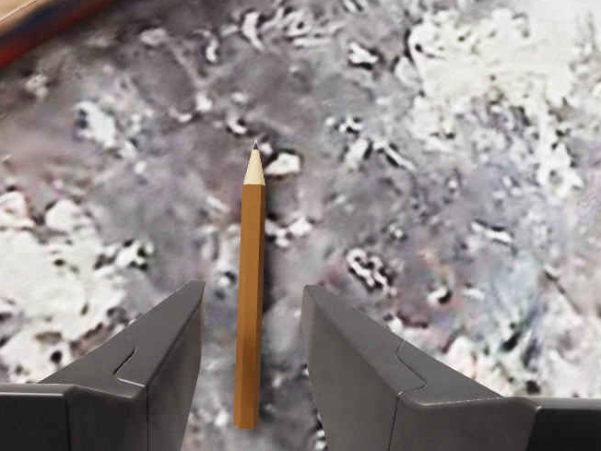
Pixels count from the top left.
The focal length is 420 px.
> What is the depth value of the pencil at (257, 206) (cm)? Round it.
About 13 cm
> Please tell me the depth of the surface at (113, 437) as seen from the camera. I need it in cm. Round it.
About 5 cm
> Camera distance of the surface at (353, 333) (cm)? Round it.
About 8 cm
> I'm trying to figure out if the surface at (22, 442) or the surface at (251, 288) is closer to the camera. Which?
The surface at (22, 442)
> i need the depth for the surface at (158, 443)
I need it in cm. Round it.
About 7 cm
